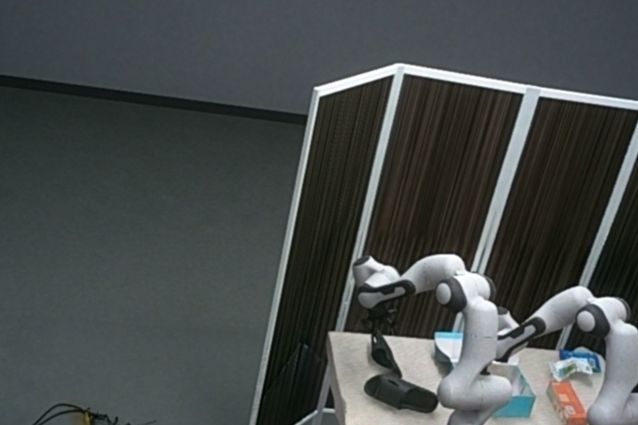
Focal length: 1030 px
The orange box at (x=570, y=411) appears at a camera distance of 3.9 metres.
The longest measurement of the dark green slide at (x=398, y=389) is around 0.3 metres.
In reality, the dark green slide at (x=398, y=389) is 0.1 metres wide.
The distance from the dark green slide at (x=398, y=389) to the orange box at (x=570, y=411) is 0.7 metres.
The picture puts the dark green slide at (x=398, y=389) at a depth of 3.7 metres.
